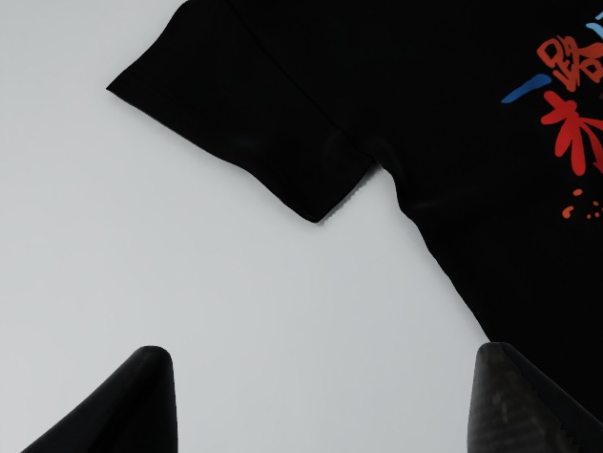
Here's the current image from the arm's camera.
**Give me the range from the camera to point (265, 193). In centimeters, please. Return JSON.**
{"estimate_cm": 44}

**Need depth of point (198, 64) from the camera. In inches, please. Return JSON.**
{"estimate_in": 19}

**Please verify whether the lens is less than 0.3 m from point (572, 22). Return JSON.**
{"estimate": false}

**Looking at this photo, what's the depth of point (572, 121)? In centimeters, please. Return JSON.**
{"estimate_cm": 45}

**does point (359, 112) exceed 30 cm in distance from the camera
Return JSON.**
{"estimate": true}

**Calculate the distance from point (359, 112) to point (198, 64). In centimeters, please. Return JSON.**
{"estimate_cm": 12}

